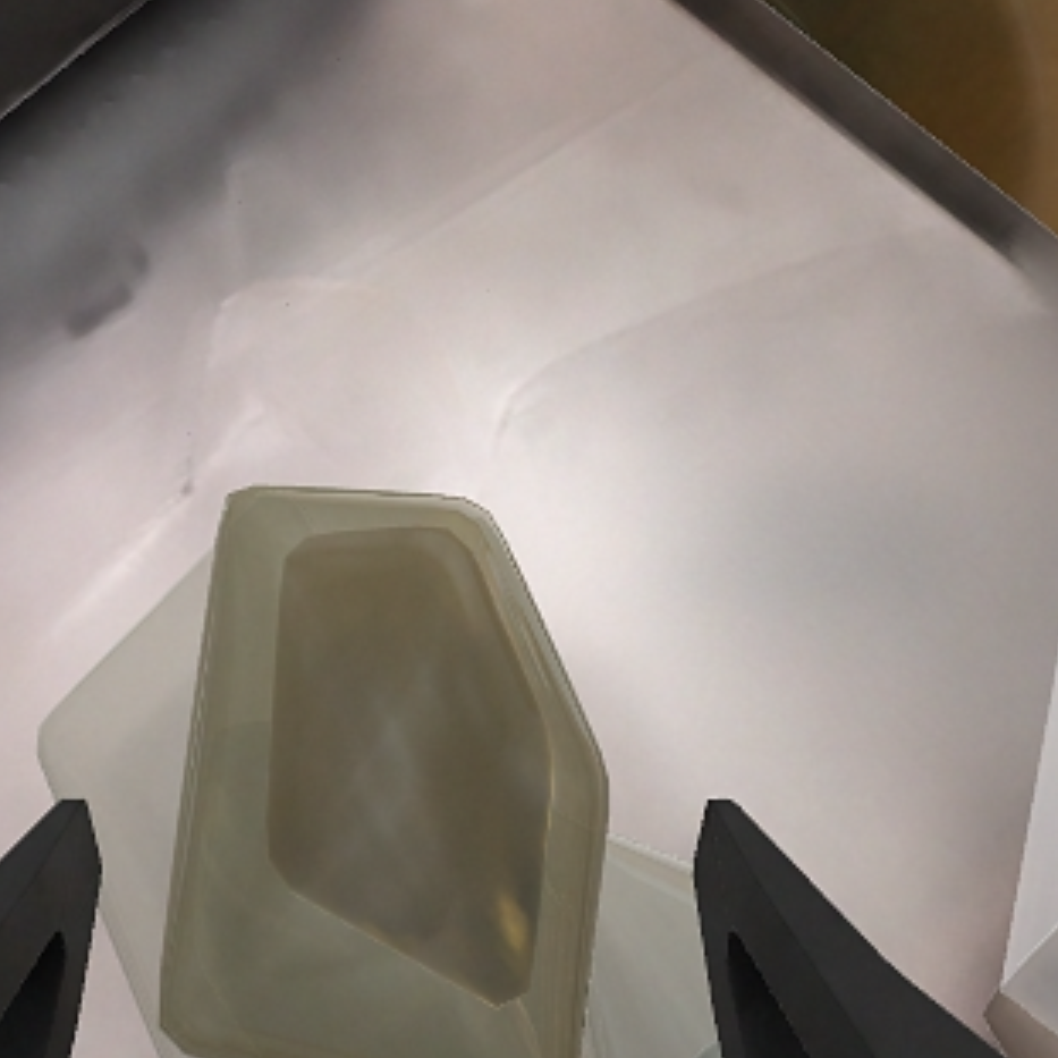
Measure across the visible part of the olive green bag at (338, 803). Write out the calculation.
Actual size ~ 5.3 cm
Edge pixels: (181, 785), (608, 835)
Apparent size = sqrt((608 - 181)**2 + (835 - 785)**2) = 430 px
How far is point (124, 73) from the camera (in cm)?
24.1
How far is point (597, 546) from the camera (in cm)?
20.0
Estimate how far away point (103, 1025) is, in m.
0.174
